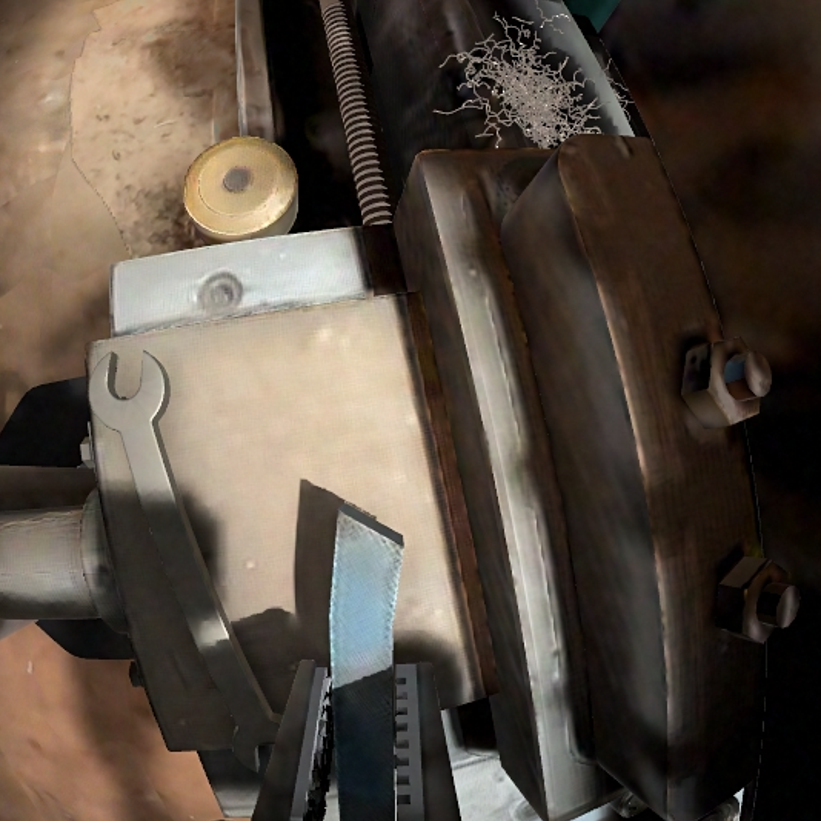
> How far do you have to raise or lower the gripper, in its own frame, to point straight at the small steel spanner (millimeters)?
up by 45 millimeters
> Relative to where the hand is now, is the small steel spanner left or right?
left
> how far do the fingers have to go forward to get to the small steel spanner
In millimeters, please.
approximately 29 millimeters
